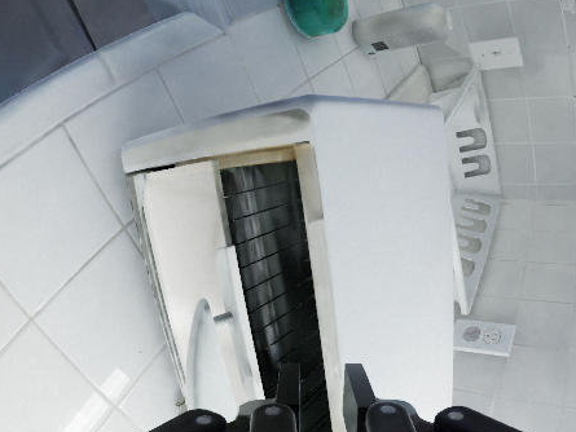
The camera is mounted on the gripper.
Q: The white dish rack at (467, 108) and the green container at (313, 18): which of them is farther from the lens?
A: The white dish rack, I'd say.
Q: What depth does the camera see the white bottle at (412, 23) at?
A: The white bottle at (412, 23) sits about 600 mm away.
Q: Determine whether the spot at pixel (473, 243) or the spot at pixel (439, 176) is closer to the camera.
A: The spot at pixel (439, 176) is the nearer one.
